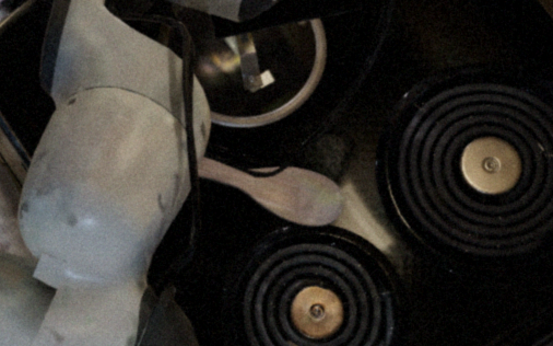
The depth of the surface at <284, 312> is 1.7 m.
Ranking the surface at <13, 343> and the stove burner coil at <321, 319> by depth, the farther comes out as the stove burner coil at <321, 319>.
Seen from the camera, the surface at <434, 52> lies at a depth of 1.8 m.
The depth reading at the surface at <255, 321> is 1.8 m.
